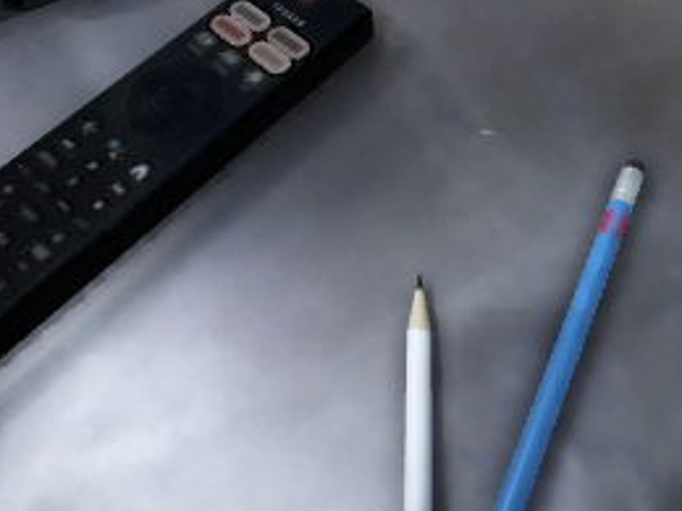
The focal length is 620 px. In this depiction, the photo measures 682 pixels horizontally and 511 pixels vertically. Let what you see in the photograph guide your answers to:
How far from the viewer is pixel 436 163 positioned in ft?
0.691

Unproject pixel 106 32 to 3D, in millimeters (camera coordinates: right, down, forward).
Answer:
(-86, -84, 255)

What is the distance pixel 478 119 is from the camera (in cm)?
21.6

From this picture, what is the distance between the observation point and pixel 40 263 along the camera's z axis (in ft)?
0.642

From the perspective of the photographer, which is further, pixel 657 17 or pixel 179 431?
pixel 657 17

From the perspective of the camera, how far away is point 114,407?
0.192 metres

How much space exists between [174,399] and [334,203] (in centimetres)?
7.8

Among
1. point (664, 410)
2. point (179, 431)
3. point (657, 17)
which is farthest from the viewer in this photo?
point (657, 17)

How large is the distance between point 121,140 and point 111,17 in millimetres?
75

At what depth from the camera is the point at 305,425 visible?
0.592 ft

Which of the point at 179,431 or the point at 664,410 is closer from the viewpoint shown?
the point at 664,410

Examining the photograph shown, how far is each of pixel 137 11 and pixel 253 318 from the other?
0.452 feet

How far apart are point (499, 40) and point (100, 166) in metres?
0.145

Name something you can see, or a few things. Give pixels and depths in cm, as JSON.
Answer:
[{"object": "white pencil", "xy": [415, 381], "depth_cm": 17.3}, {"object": "blue pencil", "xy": [510, 509], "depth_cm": 15.5}]

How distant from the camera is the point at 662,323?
0.575ft

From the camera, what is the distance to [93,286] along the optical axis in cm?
21.0

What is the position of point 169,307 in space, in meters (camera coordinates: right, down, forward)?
(-0.051, 0.017, 0.203)

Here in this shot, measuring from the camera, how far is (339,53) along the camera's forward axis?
0.730 ft
